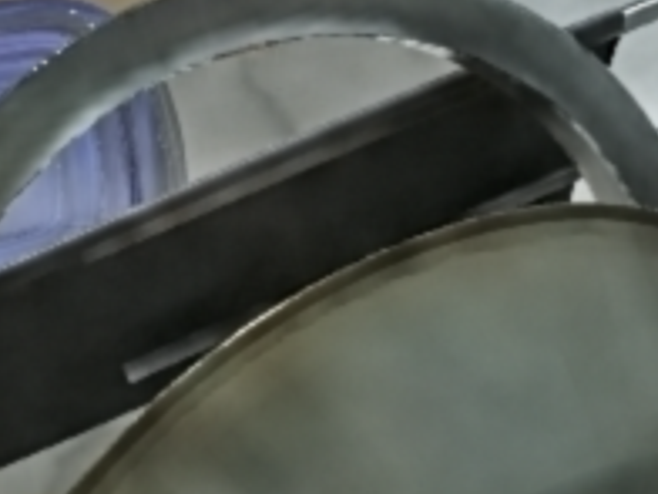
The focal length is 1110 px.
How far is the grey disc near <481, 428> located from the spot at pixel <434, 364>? approximately 9 mm
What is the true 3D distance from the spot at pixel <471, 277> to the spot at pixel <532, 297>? approximately 8 mm
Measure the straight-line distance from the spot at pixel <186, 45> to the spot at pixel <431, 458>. approximately 74 mm
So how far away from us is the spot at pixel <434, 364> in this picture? approximately 125 mm
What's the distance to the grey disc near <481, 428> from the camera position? approximately 124 mm
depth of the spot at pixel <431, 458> approximately 122 mm
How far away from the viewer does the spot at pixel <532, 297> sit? approximately 132 mm
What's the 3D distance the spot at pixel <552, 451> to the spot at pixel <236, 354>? approximately 37 mm
